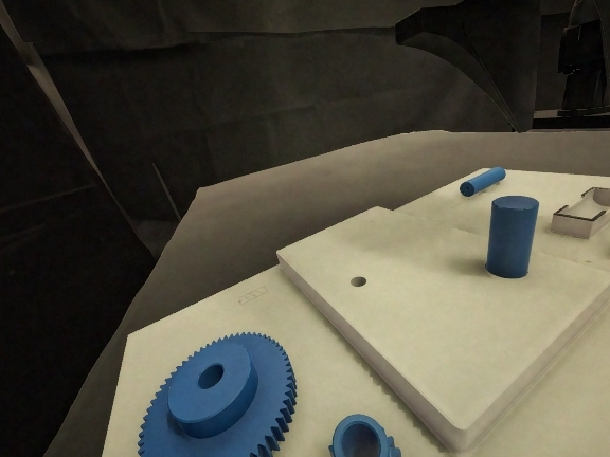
The camera sees the thin blue cylinder located at (485, 177) at a depth of two hundred thirty-nine millimetres.
From where the picture was taken, the large blue gear located at (240, 420) is about ninety-three millimetres away.
Seen from the camera, the surface at (587, 371) lies at a depth of ninety millimetres.
The surface at (523, 355) has a depth from the camera of eighty-seven millimetres.
